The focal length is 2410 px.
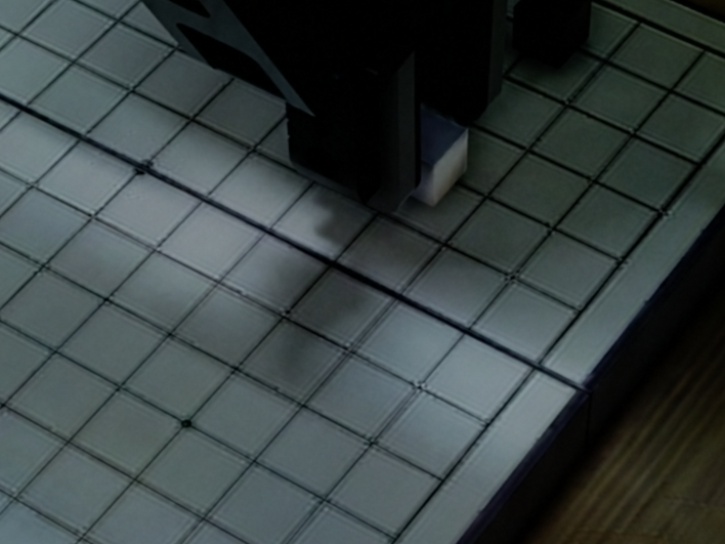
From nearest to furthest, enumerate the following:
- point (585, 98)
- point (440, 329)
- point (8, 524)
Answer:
1. point (8, 524)
2. point (440, 329)
3. point (585, 98)

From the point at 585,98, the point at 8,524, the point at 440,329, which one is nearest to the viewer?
the point at 8,524

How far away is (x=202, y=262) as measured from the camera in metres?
0.425

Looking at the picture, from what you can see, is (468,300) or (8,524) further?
(468,300)

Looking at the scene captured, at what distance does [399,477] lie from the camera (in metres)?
0.394

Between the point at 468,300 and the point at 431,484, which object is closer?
the point at 431,484

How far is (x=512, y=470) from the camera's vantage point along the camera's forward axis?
394 mm

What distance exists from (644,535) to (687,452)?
0.064 ft

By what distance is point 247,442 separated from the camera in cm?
39.9

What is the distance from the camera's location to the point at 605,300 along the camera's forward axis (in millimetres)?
418

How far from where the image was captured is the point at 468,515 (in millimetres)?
389

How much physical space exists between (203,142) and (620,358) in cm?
8.9

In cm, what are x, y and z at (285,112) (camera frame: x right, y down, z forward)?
(-1.4, -3.0, 45.0)

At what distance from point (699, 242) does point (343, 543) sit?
0.090m

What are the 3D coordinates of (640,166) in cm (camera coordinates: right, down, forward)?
(5.0, -1.9, 43.9)

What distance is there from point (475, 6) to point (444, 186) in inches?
1.39

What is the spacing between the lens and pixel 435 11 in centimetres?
42.2

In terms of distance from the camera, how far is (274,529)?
387 millimetres

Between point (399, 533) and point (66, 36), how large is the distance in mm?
132

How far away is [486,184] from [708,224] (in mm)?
40

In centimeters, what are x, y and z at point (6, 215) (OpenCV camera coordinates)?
(-6.4, -1.0, 43.3)

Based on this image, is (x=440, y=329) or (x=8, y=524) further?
(x=440, y=329)

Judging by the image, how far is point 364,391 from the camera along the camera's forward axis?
40.6 cm
